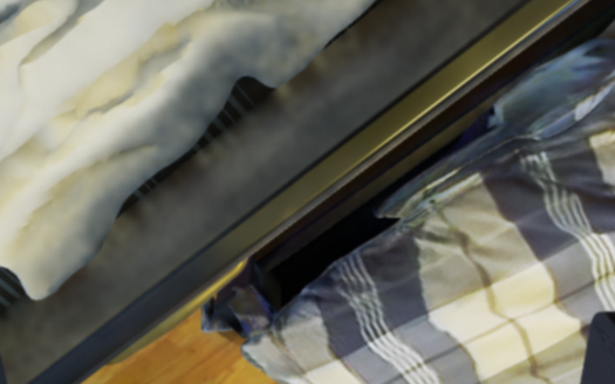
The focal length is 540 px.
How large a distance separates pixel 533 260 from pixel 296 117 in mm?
663

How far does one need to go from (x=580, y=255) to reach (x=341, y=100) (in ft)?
2.32

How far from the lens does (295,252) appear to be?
1012 mm

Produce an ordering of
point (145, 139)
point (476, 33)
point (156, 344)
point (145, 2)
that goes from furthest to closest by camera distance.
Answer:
point (156, 344), point (145, 139), point (145, 2), point (476, 33)

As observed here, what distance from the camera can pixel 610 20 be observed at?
0.84 m

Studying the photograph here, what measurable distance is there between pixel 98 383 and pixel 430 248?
120.5cm

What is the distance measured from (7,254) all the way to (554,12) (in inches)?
6.84

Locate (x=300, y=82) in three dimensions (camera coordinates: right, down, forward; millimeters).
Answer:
(-3, -50, 247)

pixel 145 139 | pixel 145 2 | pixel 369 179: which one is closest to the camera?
pixel 145 2

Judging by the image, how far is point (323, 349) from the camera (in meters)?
0.82

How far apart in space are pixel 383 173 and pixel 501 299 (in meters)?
0.28

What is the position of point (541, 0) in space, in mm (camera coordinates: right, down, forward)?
(54, -44, 122)

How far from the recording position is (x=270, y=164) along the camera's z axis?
164 millimetres

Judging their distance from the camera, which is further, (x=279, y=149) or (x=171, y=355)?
(x=171, y=355)

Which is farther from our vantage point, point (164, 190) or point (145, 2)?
point (164, 190)

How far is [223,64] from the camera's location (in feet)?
0.60

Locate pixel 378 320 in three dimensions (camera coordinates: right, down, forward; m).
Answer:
(0.107, 0.192, 0.801)

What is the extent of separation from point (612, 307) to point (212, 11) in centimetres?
81.7

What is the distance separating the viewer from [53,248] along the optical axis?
0.18m

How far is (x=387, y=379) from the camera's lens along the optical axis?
2.754 feet

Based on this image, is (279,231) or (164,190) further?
(164,190)

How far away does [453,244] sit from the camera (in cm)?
75.3

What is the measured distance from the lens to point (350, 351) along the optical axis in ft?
2.70
